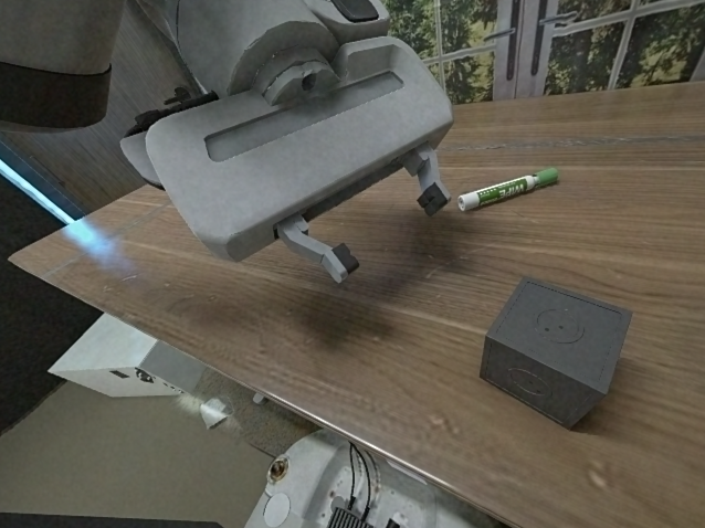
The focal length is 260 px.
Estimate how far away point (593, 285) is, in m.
0.212
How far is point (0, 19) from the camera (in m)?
0.111
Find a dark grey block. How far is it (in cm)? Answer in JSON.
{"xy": [578, 337], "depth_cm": 13.1}
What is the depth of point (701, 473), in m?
0.128
